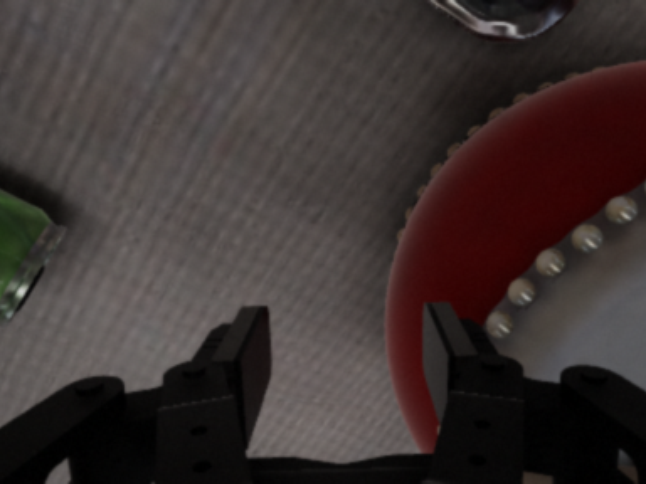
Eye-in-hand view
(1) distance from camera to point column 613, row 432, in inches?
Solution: about 3.6 in
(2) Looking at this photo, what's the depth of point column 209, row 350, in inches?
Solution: about 5.4 in
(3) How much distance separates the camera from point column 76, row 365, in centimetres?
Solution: about 31.9 cm
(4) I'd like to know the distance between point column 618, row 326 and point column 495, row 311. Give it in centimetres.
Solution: about 3.8 cm
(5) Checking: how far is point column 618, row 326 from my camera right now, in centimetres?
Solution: about 16.9 cm
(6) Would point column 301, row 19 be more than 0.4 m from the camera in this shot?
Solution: no
